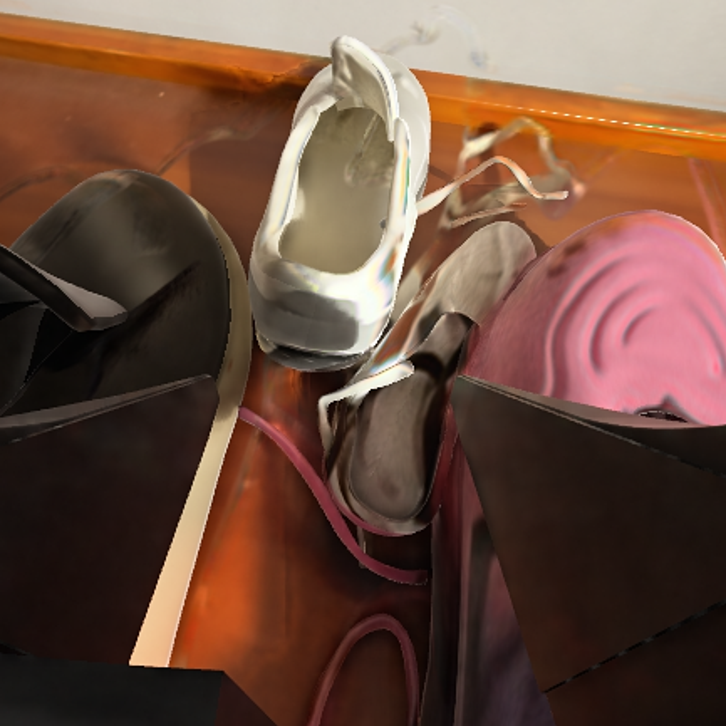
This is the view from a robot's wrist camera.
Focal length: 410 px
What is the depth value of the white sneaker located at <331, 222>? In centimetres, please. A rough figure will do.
Roughly 22 centimetres from the viewpoint.
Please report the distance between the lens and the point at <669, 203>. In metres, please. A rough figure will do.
Estimated at 0.28 metres.
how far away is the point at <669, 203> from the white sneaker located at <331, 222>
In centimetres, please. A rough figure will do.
Around 23 centimetres.
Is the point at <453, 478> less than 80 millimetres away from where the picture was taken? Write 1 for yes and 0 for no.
0
